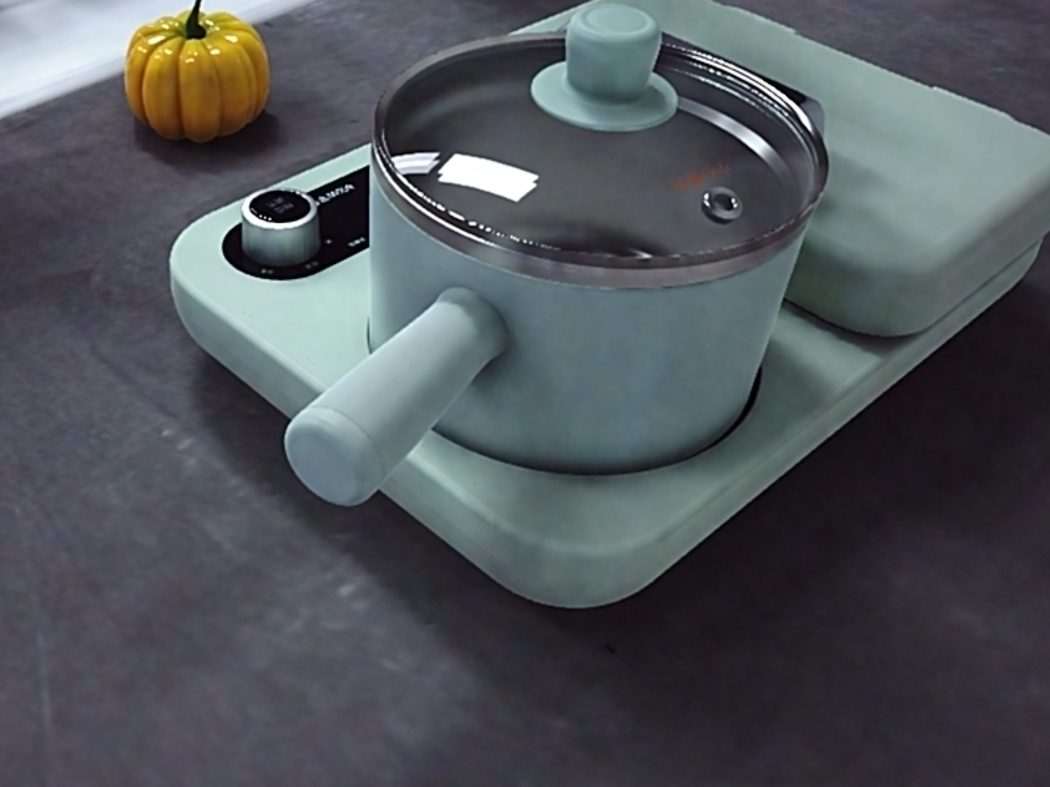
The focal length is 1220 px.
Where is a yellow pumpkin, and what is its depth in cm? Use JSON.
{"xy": [225, 67], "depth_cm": 67.5}
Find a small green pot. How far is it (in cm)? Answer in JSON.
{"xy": [553, 349], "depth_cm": 39.9}
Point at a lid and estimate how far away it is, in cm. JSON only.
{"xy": [656, 179], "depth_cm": 38.8}
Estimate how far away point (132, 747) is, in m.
0.410
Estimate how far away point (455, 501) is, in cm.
42.7
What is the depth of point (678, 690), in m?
0.434
